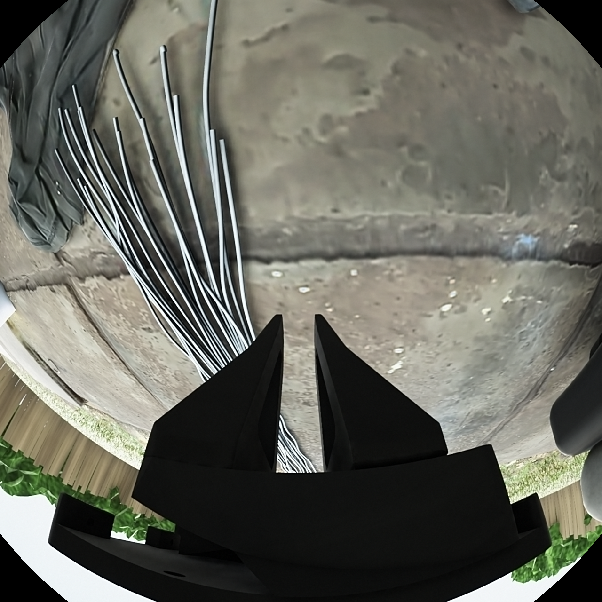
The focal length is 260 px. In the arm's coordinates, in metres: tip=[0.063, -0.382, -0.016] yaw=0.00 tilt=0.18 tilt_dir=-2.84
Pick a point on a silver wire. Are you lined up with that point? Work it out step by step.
Silver wire: pixel (190, 306)
Spot straight below the gripper: (317, 245)
Offset right in the image ≈ -0.106 m
Offset up in the image ≈ -0.055 m
Image right, in the arm's axes = (cos(yaw), sin(yaw)) = (cos(0.00), sin(0.00)) = (1.000, 0.000)
Image up, in the arm's axes = (-sin(yaw), cos(yaw)) = (0.000, 1.000)
Move = offset right × image right + offset up × image up = -0.106 × (1.000, 0.000) + (-0.055) × (0.000, 1.000) = (-0.106, -0.055) m
Target = tip + move = (0.063, -0.382) + (-0.106, -0.055) = (-0.043, -0.437) m
Distance to move = √((-0.106)² + (-0.055)²) = 0.119 m
Lined up (within 0.02 m)? 0.119 ≥ 0.02, so no
